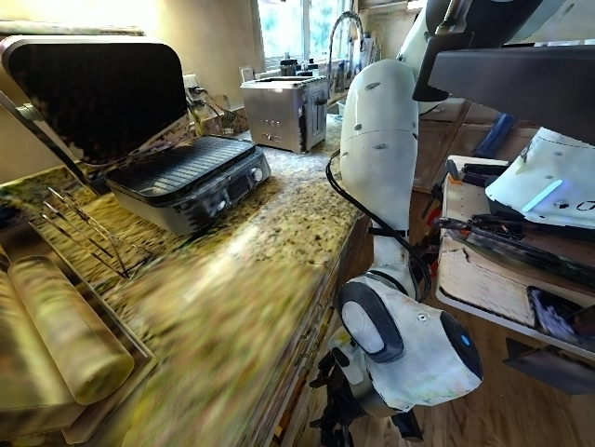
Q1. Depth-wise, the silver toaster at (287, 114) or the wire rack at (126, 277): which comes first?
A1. wire rack

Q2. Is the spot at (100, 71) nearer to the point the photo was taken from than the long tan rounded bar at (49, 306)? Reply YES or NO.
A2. NO

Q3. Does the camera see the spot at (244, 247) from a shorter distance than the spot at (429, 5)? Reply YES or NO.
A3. NO

